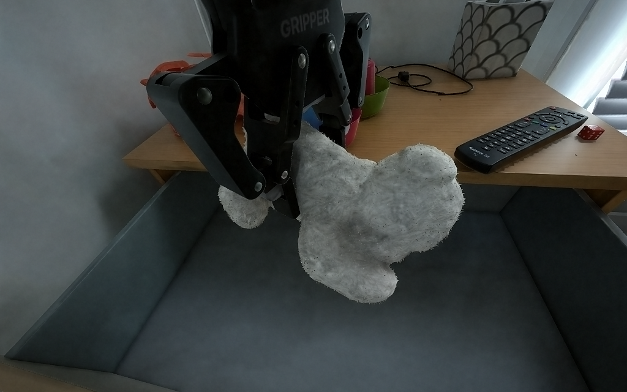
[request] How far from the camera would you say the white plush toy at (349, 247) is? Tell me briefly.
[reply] Close to 133 mm.
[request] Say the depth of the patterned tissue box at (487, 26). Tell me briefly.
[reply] Roughly 431 mm.
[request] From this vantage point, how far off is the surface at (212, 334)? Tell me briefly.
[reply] 393 mm, roughly.
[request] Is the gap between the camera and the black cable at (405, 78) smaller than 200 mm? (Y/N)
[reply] N
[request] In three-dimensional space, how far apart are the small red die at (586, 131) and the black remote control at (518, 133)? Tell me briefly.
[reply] 113 mm
